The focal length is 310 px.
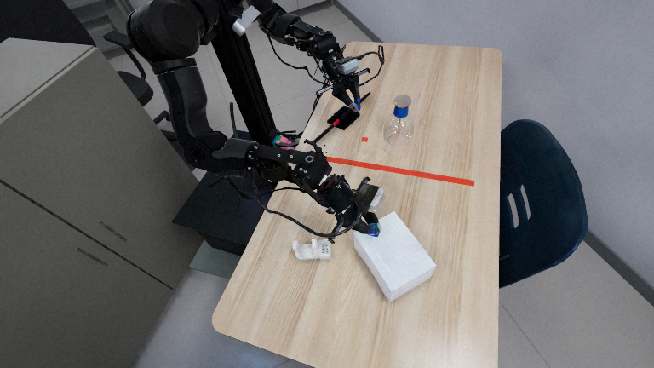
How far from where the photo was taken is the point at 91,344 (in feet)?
3.707

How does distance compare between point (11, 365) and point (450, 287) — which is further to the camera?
point (11, 365)

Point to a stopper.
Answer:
(404,104)

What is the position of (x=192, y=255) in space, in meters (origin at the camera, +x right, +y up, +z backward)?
(-0.669, -0.359, -1.564)

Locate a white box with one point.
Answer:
(397, 273)

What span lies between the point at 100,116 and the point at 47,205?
308 millimetres

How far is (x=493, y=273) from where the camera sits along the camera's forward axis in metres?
0.704

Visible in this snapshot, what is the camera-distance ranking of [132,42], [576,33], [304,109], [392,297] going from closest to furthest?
[132,42]
[392,297]
[576,33]
[304,109]

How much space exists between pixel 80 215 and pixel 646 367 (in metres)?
2.030

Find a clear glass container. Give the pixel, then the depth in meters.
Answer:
[393,130], 0.896 meters

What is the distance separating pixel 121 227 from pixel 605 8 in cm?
181.6

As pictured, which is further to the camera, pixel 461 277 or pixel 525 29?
pixel 525 29

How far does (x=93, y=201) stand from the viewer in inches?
40.69

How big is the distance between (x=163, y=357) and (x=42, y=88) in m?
1.139

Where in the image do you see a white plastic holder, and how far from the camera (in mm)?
(323, 251), 781 mm

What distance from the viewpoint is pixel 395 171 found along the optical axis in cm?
90.5

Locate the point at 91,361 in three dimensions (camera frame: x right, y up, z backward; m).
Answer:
(-0.858, -0.647, -1.144)

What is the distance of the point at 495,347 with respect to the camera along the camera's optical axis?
2.029 ft

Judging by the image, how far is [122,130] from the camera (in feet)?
3.547

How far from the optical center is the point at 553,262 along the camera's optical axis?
672 mm

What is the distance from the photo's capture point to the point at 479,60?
115.9cm
